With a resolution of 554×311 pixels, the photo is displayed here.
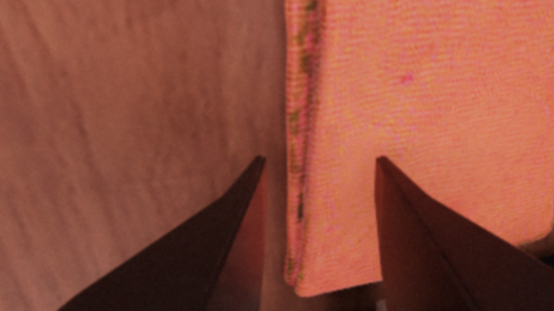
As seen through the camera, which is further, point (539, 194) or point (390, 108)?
point (539, 194)

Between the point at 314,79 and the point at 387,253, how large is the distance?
51mm

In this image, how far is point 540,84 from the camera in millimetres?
149

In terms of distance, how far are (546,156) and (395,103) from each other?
70 millimetres

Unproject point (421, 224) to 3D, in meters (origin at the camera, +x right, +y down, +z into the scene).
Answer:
(0.027, 0.013, 0.087)

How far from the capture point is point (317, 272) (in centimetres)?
15.9

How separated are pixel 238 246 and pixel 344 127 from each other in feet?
0.197

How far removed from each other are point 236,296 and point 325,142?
0.198 ft

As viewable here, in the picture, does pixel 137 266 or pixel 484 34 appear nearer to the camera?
pixel 137 266

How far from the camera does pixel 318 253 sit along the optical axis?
0.509 ft

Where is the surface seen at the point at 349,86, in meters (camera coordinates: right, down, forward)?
(0.020, -0.019, 0.129)

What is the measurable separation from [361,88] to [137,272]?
8.1 centimetres

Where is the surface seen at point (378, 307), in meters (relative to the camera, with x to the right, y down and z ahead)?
(0.036, 0.054, 0.171)

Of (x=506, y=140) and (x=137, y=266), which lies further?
(x=506, y=140)

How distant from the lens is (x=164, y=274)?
0.239 ft

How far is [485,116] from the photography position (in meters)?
0.149

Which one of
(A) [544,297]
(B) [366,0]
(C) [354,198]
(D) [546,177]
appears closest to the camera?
(A) [544,297]

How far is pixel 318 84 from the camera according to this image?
0.422ft

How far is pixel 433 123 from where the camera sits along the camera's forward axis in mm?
144

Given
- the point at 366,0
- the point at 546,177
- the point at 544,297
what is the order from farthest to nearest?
the point at 546,177 → the point at 366,0 → the point at 544,297

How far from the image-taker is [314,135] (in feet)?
0.443

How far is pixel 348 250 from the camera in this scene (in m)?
0.159

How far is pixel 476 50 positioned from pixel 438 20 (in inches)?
0.69
